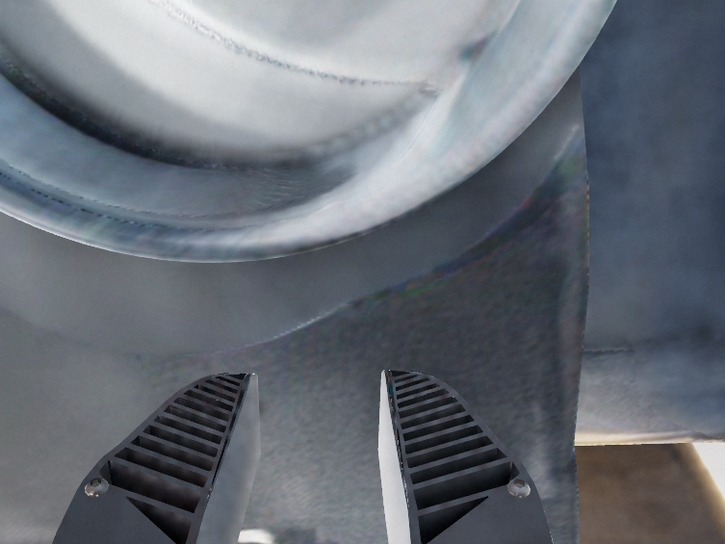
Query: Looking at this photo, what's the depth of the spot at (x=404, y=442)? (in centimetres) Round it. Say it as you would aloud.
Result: thirteen centimetres
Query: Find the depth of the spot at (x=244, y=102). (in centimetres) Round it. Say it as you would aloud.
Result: seventeen centimetres
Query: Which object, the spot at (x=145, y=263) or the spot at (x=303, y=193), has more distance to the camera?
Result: the spot at (x=145, y=263)
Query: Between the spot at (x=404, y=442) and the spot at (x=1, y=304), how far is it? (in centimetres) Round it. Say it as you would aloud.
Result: thirteen centimetres
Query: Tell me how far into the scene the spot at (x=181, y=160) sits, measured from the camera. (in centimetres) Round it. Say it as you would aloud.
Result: eighteen centimetres
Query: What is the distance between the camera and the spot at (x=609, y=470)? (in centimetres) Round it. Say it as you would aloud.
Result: forty-four centimetres
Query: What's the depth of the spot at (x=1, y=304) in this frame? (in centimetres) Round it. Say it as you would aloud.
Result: twenty centimetres
